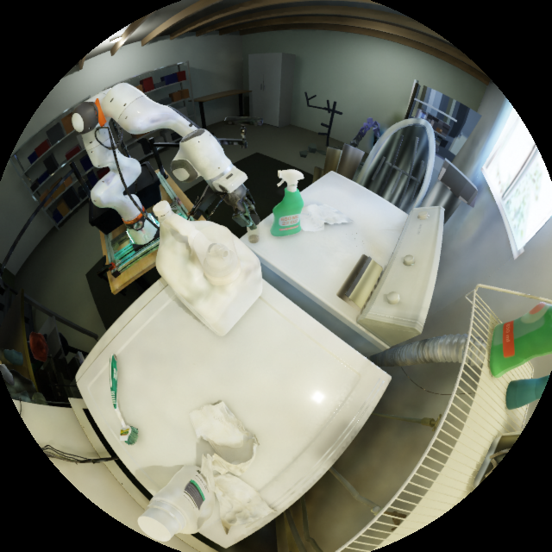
Q: What distance is the white bottle at (191, 479) from the camera at in inches?
A: 9.1 in.
Q: how far away is the surface at (314, 316) from the camera in this shot
In inches, please.
A: 29.3 in.
Q: How far back from the lens is the crumpled paper towel at (219, 430) in inches?
A: 13.5 in.
Q: Does the surface at (385, 449) fall at a range of less than 8 in from the camera?
A: No.
Q: camera to the green spray bottle at (291, 203) distance pls
In inches, please.
A: 24.5 in.
